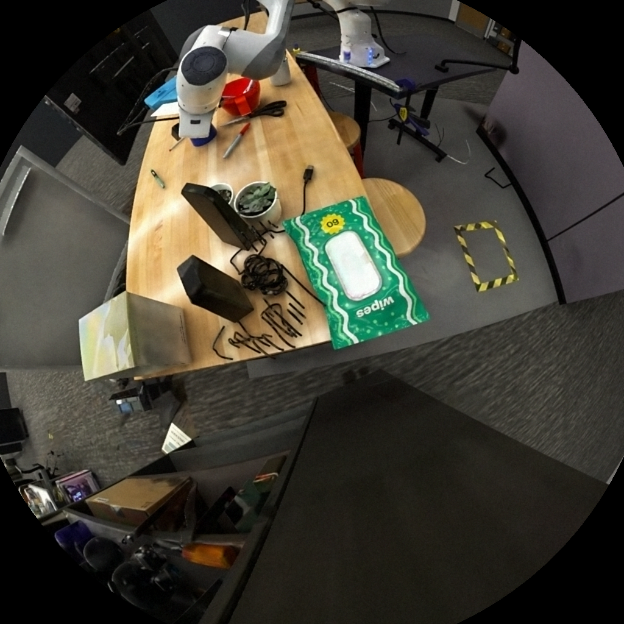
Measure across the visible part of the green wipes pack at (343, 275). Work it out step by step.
Real size ≈ 14.4 cm
Opposite edges: (313, 288), (395, 253)
Apparent size = √((395 - 313)² + (288 - 253)²) = 89 px
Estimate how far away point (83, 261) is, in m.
1.011
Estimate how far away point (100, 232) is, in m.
1.066
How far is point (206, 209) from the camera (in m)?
0.303
